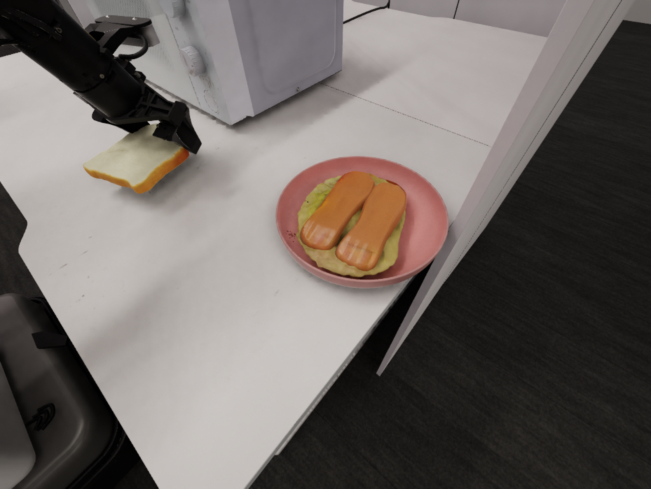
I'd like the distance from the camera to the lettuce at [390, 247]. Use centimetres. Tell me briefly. The depth is 31.5 centimeters.
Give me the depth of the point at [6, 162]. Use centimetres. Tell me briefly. I'd estimate 47.4 centimeters.
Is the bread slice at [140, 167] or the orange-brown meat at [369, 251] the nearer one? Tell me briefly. The orange-brown meat is closest.
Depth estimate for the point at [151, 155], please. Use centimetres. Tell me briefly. 38.7 centimeters or so.
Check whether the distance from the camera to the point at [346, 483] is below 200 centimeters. yes
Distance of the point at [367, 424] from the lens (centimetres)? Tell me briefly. Maybe 86.8 centimeters.
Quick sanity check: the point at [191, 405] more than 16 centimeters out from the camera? yes
